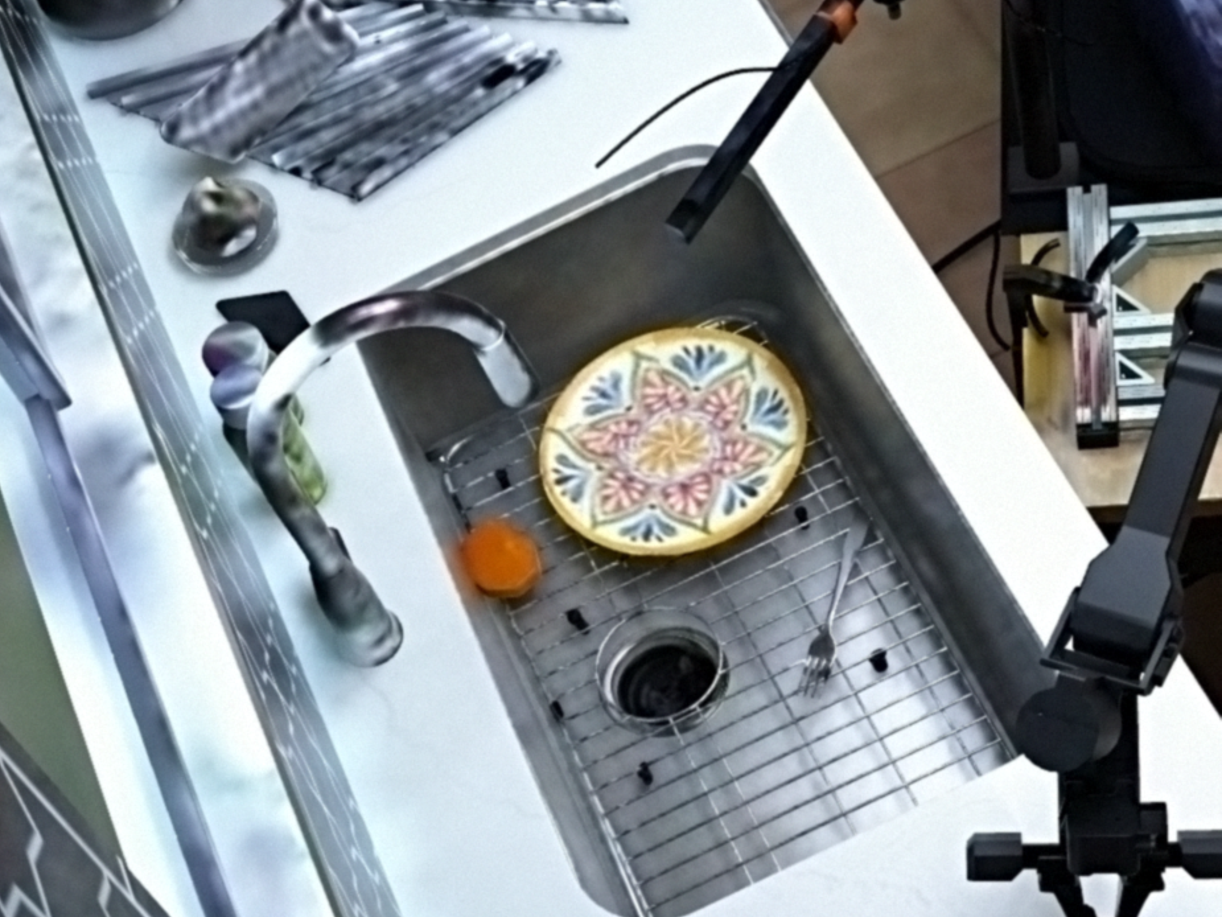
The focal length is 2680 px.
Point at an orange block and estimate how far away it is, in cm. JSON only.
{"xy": [509, 563], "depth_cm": 256.3}
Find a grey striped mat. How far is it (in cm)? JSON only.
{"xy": [333, 70], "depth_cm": 264.0}
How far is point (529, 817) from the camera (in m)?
2.191
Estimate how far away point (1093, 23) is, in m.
2.720
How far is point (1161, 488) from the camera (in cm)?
186.6
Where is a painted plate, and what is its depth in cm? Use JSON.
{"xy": [683, 456], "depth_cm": 259.2}
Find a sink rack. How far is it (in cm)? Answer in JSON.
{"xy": [876, 662], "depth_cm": 244.2}
